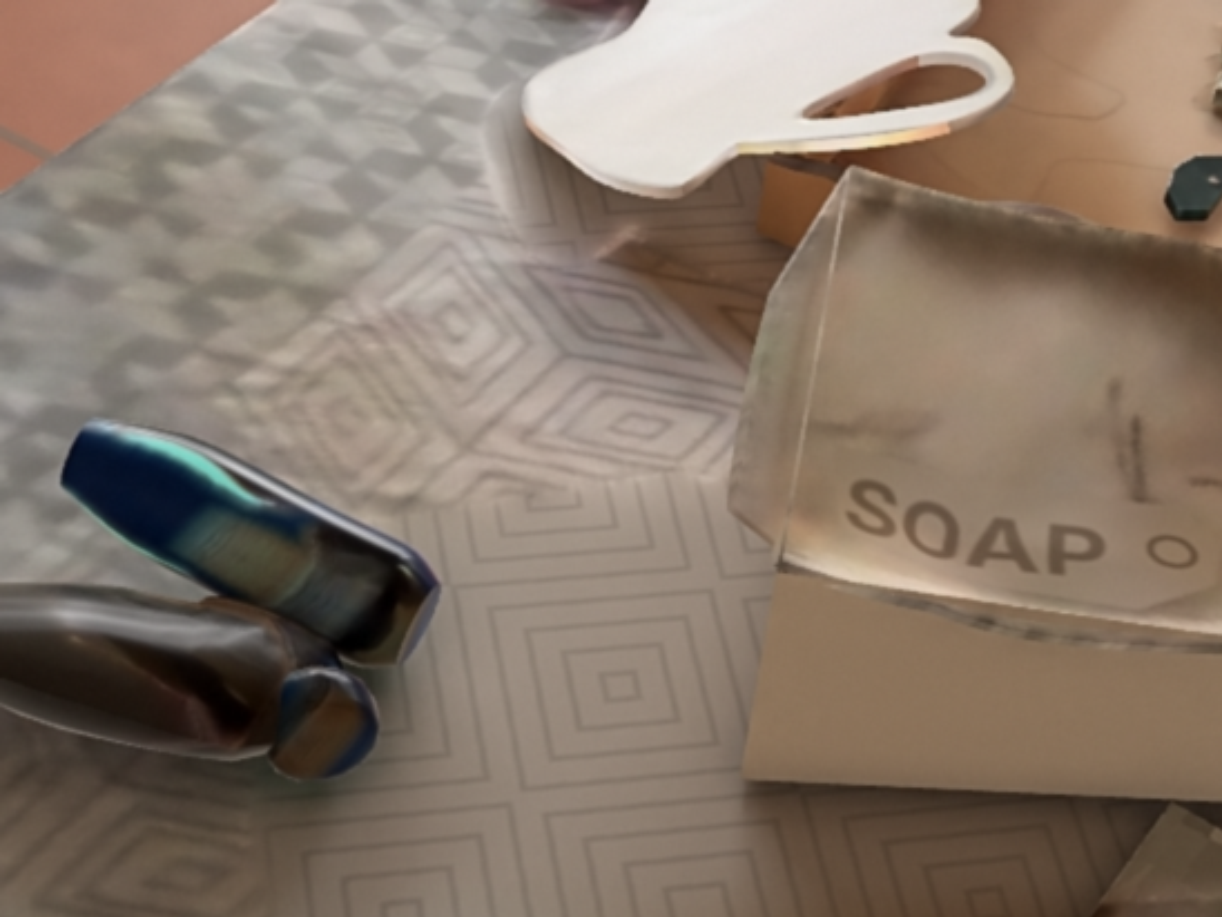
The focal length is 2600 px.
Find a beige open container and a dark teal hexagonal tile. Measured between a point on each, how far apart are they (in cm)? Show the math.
Beige open container: pixel (1078, 527), depth ≈ 63.2 cm
Dark teal hexagonal tile: pixel (1187, 188), depth ≈ 81.3 cm
Difference across the image ≈ 12.2 cm
Depth difference = 81.3 - 63.2 = 18.1 cm
Distance = sqrt(difference across the image^2 + depth difference^2) = sqrt(12.2^2 + 18.1^2) = 21.8 cm
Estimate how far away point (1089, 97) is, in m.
0.846
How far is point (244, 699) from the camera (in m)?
0.616
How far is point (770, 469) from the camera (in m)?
0.617
